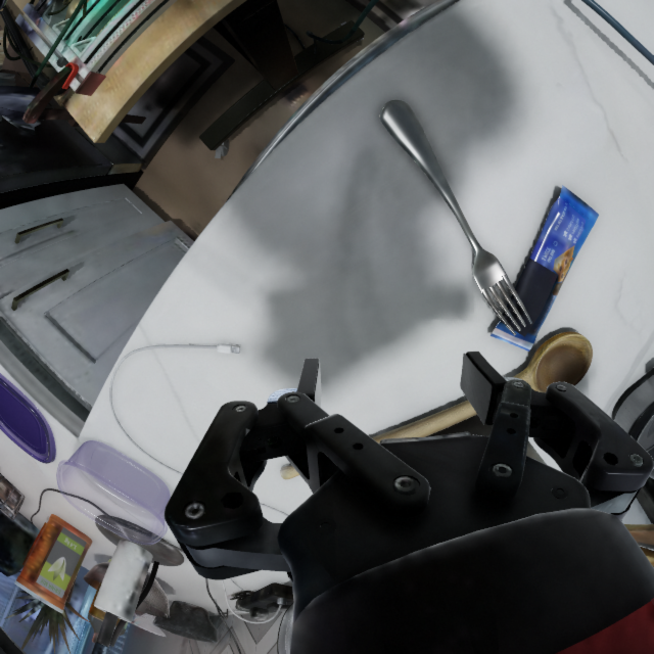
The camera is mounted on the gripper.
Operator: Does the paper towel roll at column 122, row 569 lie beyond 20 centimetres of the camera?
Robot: yes
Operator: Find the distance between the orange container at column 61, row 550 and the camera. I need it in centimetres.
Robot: 43.6
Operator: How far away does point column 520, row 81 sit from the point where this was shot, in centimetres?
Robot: 15.9
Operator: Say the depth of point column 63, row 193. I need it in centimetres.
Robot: 63.5
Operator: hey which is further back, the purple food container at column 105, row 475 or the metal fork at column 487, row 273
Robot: purple food container
